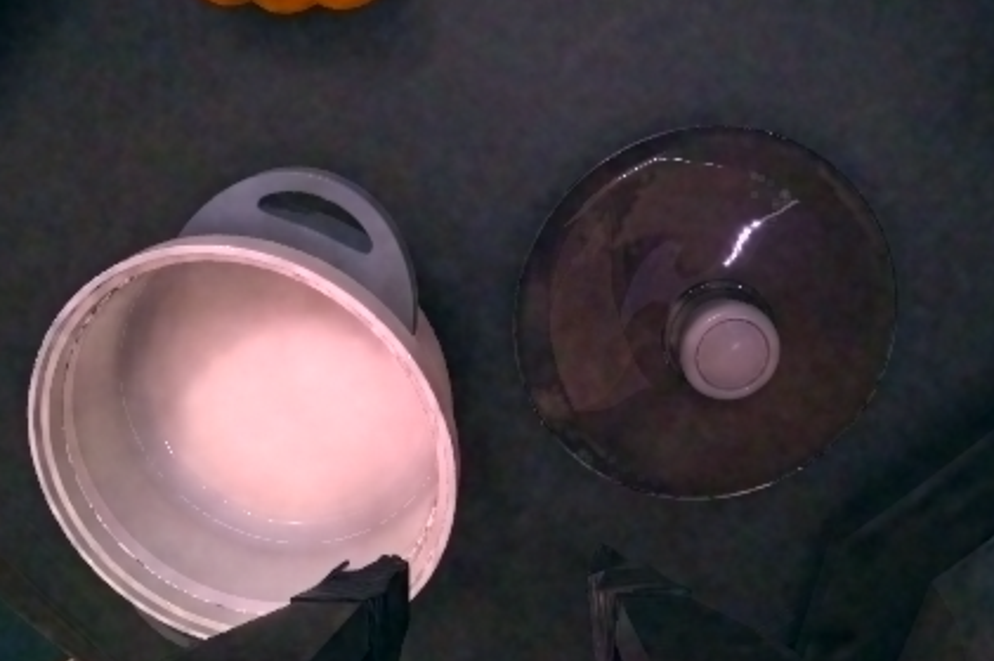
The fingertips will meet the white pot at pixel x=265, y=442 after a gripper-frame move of 79 mm to the left, 17 mm down and 87 mm forward.
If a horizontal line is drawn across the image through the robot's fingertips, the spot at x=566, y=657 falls below it.
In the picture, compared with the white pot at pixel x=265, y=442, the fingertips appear lower.
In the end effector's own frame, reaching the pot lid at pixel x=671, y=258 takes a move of 43 mm to the right, 43 mm up and 77 mm forward.
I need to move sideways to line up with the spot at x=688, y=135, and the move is 47 mm to the right.
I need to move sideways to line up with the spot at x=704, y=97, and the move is 53 mm to the right.
